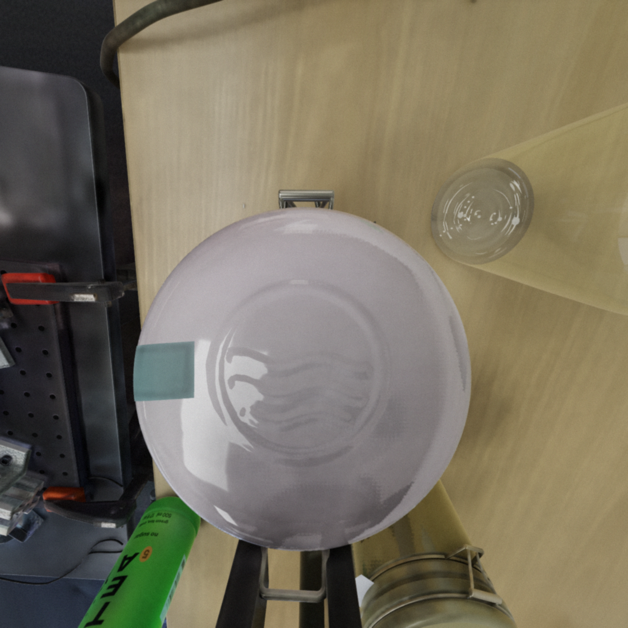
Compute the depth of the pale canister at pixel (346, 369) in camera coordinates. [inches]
3.0 inches.
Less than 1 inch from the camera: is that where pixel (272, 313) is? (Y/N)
N.
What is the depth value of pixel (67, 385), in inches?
11.8 inches.
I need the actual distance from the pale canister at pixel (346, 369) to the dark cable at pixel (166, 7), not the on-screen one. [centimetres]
26.2 centimetres.
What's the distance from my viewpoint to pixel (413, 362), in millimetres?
76 millimetres.
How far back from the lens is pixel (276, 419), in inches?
2.9 inches.
